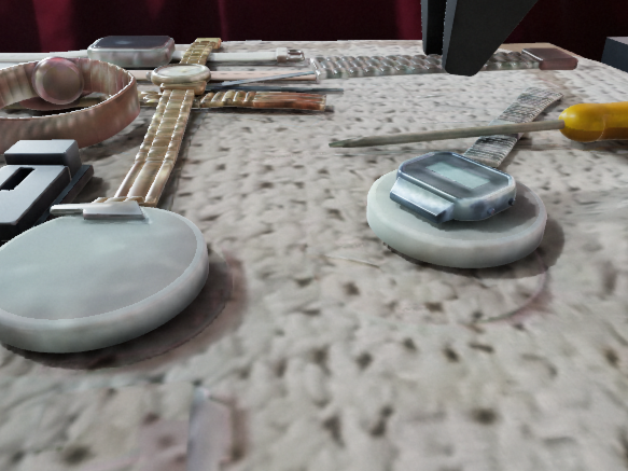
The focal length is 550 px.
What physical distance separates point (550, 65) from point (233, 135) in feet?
0.45

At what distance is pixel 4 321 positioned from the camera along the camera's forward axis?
5.03 inches

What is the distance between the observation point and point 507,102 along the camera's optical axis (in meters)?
0.29

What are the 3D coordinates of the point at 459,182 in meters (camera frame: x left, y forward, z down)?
(-0.045, 0.166, -0.016)

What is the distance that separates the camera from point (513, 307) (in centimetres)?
14.3

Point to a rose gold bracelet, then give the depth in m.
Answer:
[95, 127], 0.234 m

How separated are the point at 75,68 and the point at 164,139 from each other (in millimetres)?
67

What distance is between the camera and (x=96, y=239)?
0.511 ft

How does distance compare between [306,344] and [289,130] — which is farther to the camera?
[289,130]

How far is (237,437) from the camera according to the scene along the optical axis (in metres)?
0.11

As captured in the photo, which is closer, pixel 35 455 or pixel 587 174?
pixel 35 455

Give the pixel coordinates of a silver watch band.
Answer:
(524, 107)

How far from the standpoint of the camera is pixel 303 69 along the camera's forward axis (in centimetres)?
34.6

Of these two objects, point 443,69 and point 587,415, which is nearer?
point 587,415

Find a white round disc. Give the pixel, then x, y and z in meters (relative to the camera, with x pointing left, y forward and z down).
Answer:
(71, 304), at (0.056, 0.132, 0.016)

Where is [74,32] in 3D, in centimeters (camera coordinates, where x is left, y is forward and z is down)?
(19.5, 45.1, -16.6)

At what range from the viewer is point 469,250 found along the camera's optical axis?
0.500 feet

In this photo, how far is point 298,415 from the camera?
0.377ft

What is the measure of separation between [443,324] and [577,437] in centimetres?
3.9

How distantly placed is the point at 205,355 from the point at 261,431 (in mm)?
26
